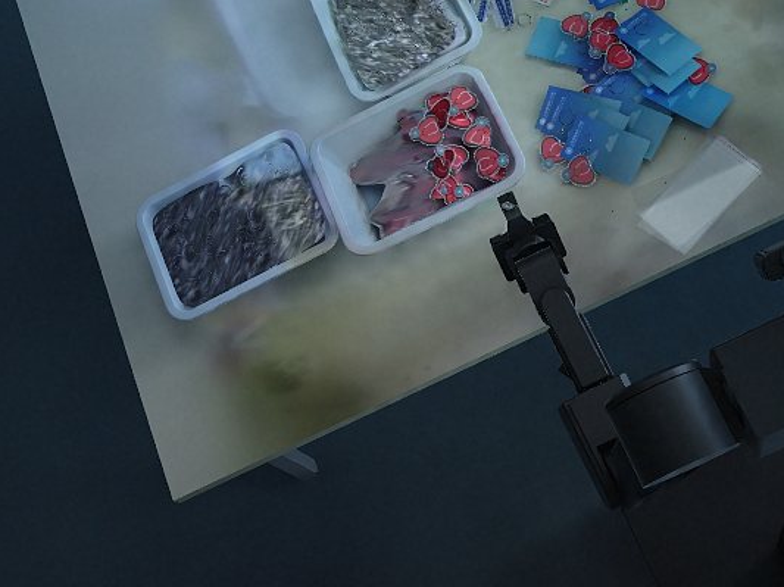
true width of the loose chains at pixel [199, 252] (m): 0.3
true distance the loose chains at pixel [199, 252] to the white plastic bin at pixel [340, 197] (m): 0.3
